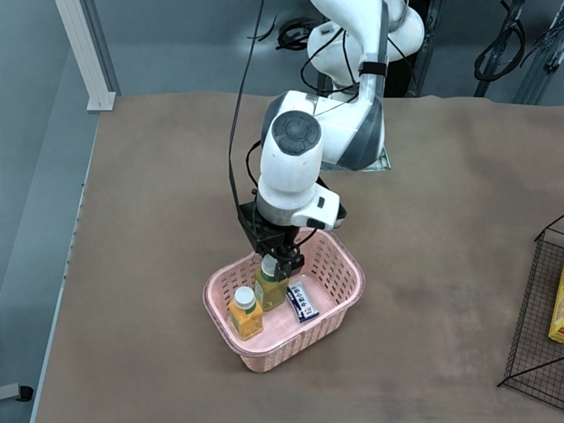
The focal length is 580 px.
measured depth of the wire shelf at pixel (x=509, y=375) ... 1.14 m
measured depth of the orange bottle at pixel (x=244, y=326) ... 1.17 m
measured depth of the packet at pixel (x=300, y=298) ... 1.27 m
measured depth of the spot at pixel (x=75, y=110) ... 2.63 m
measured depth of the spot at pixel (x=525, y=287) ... 1.32 m
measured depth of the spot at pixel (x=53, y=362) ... 1.20 m
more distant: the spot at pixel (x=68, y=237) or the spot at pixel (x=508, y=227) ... The spot at pixel (x=68, y=237)
